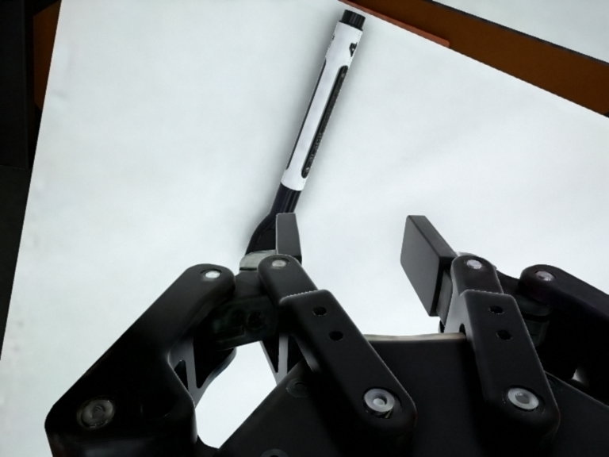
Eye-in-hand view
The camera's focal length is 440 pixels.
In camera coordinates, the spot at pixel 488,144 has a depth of 8.0 in.
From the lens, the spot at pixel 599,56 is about 7.5 in away.
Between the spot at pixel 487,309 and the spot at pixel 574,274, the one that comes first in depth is the spot at pixel 487,309.
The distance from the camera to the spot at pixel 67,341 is 9.4 in.
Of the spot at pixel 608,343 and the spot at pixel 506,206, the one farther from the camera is the spot at pixel 506,206.
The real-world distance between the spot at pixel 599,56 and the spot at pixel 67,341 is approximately 11.6 in.
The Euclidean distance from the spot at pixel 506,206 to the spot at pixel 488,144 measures 1.4 in.
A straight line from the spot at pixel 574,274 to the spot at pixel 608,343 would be 5.9 in long.
